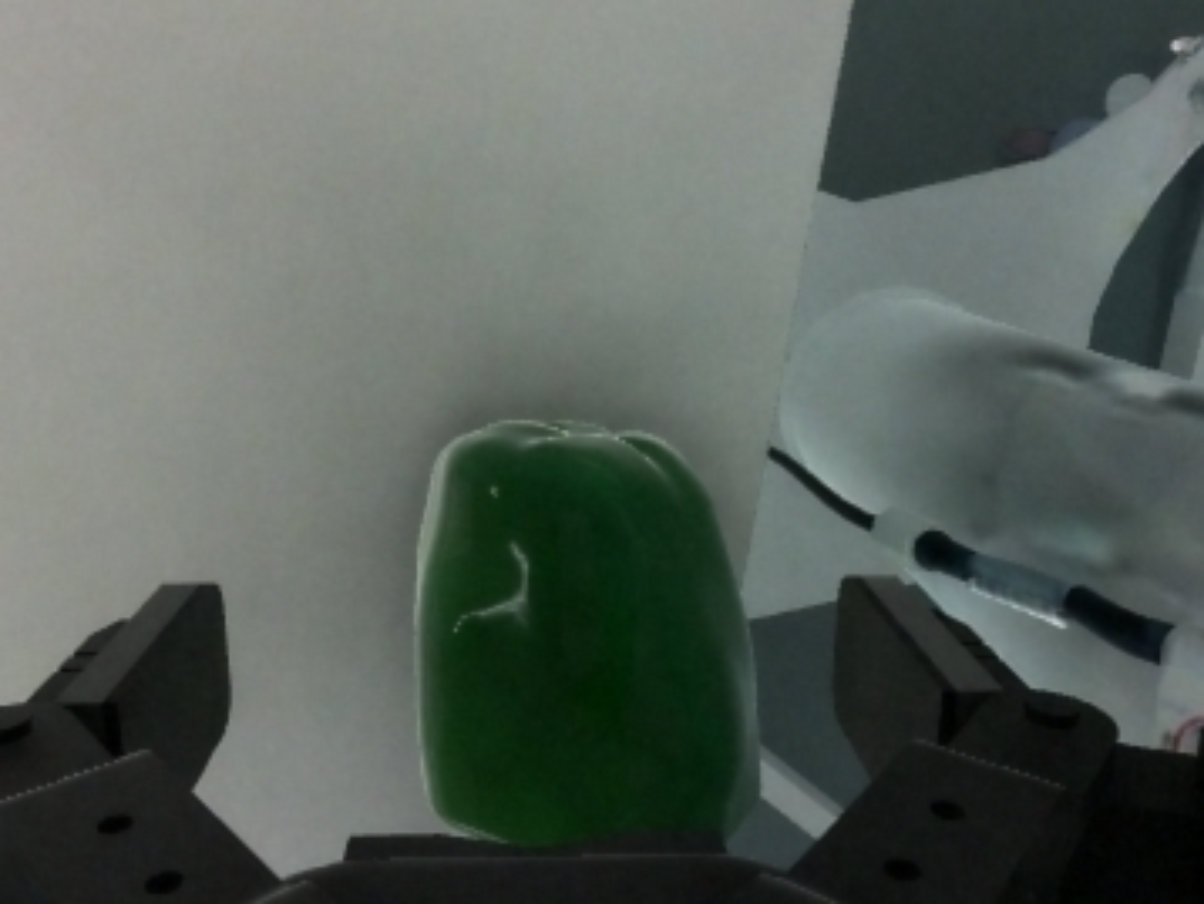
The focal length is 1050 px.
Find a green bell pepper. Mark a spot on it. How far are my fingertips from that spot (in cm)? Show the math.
Where the fingertips would meet: pixel (533, 627), depth ≈ 15.3 cm
Green bell pepper: pixel (526, 707), depth ≈ 19.2 cm
Ahead = object depth - fingertip depth = 19.2 - 15.3 = 3.9 cm
Right of the fingertips ≈ -0.2 cm
Down from the fingertips ≈ 2.1 cm
Distance = √(ahead² + right² + down²) = √(3.9² + (-0.2)² + 2.1²) = 4.4 cm
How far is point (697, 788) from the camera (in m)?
0.189
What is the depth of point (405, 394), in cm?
24.5
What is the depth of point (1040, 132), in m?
0.918
